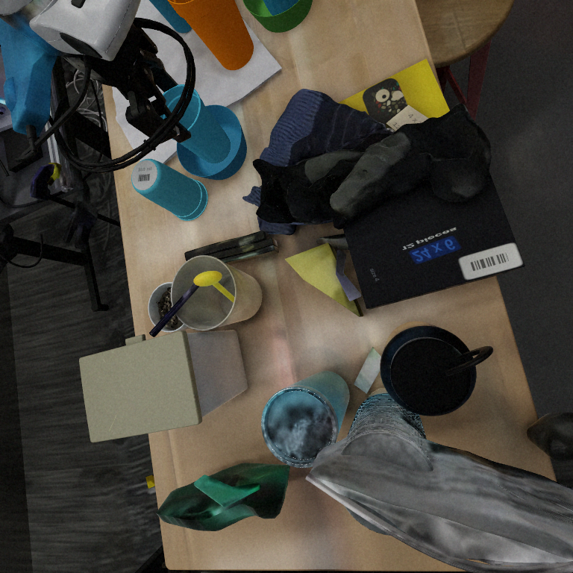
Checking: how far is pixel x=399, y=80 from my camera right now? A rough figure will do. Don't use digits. fifty centimetres
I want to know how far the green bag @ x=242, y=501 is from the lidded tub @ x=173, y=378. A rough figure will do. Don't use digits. sixteen centimetres
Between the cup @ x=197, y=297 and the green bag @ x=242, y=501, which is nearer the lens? the green bag
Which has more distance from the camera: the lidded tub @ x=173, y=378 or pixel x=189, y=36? pixel x=189, y=36
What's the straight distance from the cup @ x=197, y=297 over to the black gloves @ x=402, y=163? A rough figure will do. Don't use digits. thirty-four centimetres
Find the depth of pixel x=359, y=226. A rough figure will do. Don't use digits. forty-six centimetres
